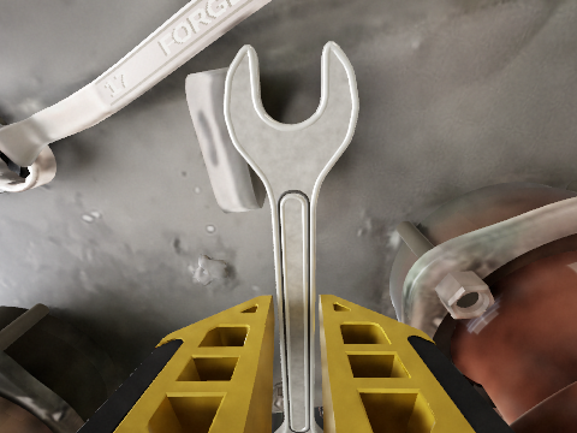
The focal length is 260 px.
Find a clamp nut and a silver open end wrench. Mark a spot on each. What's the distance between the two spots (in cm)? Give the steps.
Clamp nut: pixel (454, 290), depth ≈ 8.8 cm
Silver open end wrench: pixel (322, 136), depth ≈ 6.8 cm
Gap across the image ≈ 6.6 cm
Depth gap = 8.8 - 6.8 = 2.0 cm
Distance = √(gap across the image² + depth gap²) = √(6.6² + 2.0²) = 6.9 cm
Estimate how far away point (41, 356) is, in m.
0.14
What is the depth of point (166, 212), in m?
0.14
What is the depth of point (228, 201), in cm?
9.6
